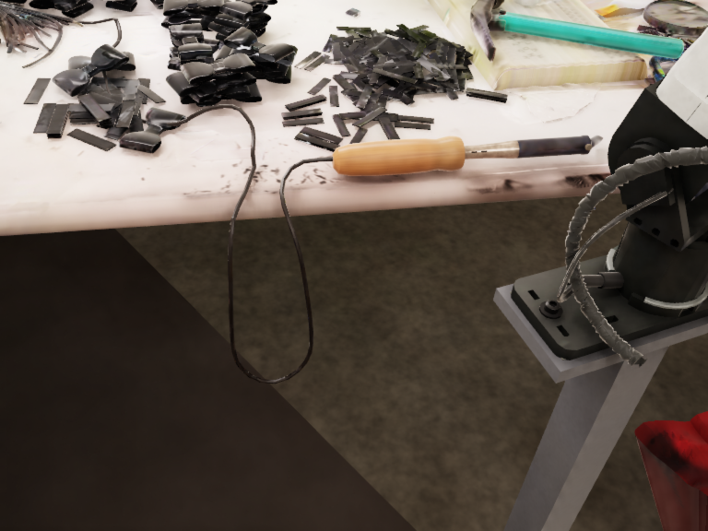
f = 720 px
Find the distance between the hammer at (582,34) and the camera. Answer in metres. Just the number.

0.77

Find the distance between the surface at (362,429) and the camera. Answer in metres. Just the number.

1.25

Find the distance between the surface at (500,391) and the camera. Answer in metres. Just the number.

1.33

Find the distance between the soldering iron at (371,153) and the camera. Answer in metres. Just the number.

0.60

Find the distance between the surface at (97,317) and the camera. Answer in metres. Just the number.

1.41

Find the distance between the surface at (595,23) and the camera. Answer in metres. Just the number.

0.82

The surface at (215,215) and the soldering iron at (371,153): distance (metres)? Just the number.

0.14

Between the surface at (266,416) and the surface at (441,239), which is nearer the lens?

surface at (266,416)

